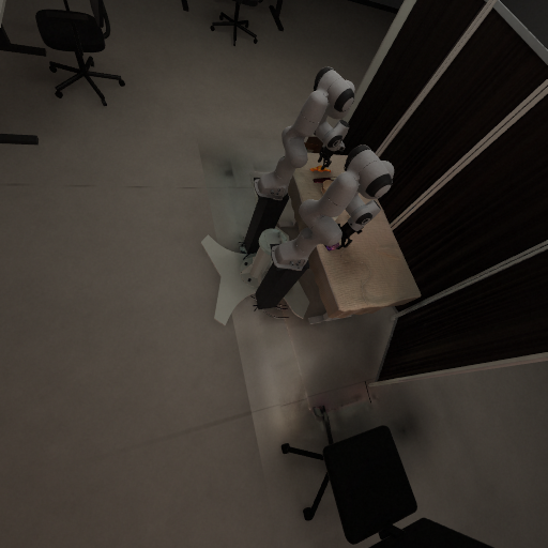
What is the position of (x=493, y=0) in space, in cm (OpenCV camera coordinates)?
(113.9, -141.7, 145.5)

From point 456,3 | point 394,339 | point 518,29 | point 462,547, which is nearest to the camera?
point 462,547

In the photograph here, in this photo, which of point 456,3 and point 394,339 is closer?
point 456,3

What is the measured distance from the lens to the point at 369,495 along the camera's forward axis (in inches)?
56.61

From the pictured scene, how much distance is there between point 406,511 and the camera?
4.764 feet

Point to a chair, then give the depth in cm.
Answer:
[364,475], 147.0 cm

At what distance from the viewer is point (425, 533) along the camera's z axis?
1289 millimetres

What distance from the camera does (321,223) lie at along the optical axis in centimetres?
129.5

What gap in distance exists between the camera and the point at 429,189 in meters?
1.894

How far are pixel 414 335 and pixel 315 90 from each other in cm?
172.9

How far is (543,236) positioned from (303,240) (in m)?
1.256

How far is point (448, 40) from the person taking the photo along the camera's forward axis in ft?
5.462

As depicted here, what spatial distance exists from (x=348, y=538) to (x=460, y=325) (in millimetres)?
1272

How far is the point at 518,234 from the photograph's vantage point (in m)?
1.553

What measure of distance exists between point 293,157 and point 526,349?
1393mm

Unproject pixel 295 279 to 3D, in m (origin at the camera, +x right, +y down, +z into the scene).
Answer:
(0.140, 0.038, 1.797)

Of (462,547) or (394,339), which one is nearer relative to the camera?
(462,547)

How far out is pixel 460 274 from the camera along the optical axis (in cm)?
189.6
